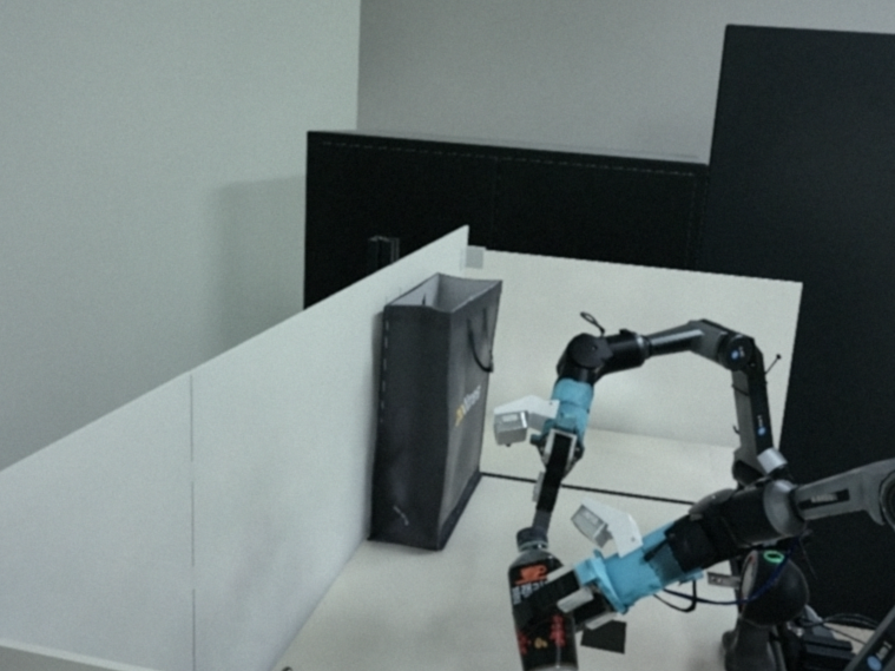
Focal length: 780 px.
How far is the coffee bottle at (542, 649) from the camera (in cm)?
86.1
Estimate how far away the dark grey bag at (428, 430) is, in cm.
138.2
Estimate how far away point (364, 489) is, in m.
1.257
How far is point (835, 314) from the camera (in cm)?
227.8
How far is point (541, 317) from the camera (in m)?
1.787
